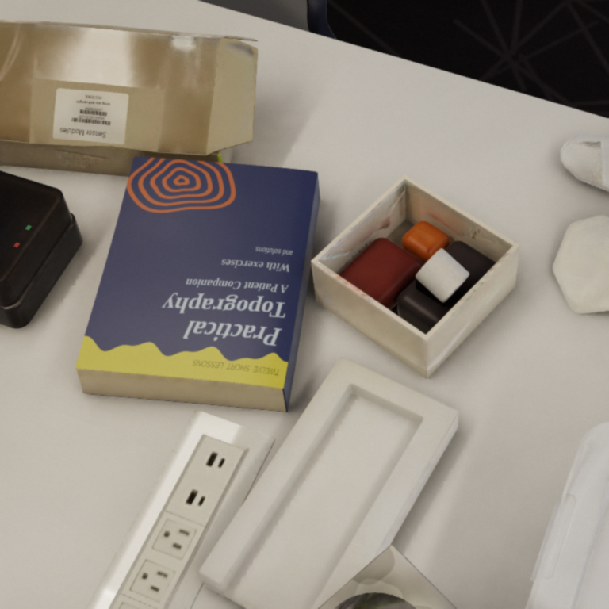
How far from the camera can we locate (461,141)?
1.161 metres

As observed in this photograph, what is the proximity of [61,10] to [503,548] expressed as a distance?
796 millimetres

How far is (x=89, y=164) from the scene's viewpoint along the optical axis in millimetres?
1166

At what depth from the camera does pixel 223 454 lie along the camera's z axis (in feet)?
3.225

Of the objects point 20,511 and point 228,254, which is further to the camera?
point 228,254

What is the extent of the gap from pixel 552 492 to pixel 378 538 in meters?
0.151

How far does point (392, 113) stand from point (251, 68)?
0.540ft

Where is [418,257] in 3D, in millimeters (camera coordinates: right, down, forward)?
(104, -43, 1058)

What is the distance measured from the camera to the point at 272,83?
1.229 meters

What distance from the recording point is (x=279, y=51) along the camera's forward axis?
4.120 ft

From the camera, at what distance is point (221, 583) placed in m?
0.893

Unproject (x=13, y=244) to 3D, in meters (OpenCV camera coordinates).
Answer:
(-0.262, -0.054, 1.042)

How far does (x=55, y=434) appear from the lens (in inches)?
39.71

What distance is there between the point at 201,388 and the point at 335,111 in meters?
0.363

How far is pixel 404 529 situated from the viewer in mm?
933

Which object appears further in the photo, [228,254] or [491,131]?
[491,131]

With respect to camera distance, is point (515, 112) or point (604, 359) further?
point (515, 112)
